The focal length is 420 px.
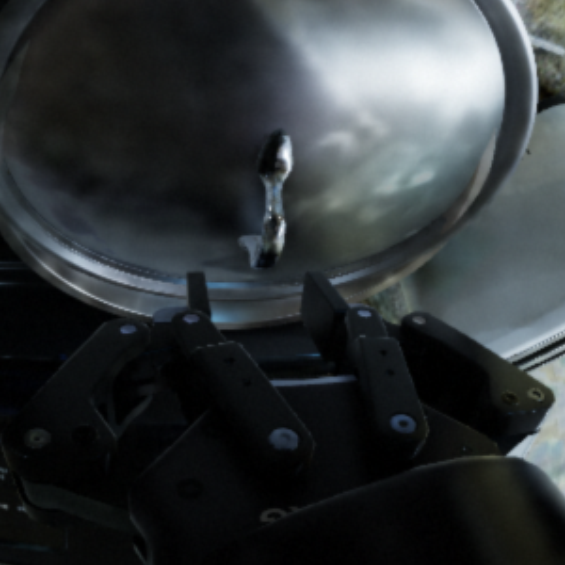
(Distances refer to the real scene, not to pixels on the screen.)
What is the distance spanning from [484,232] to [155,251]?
284 millimetres

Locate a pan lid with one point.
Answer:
(255, 51)

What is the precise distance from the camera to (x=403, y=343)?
0.437ft

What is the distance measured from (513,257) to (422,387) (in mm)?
249

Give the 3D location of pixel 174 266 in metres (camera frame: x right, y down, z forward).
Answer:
(-0.079, -0.012, 0.301)

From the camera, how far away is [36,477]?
0.218ft

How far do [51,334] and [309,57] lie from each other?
331 mm

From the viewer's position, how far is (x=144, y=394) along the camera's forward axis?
11.8cm

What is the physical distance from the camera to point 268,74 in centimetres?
15.0

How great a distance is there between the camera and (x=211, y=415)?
0.089 metres

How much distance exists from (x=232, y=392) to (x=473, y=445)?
0.058 metres

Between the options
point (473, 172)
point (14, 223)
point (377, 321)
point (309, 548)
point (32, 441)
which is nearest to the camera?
point (309, 548)

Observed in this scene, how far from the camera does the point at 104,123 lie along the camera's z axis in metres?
0.161

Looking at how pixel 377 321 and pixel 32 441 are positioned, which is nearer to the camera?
pixel 32 441

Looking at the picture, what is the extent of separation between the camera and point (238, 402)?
0.276ft

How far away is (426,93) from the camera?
17.2 centimetres

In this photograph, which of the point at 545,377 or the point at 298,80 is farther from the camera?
the point at 545,377

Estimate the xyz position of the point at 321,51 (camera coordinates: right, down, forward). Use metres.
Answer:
(0.019, -0.087, 0.145)
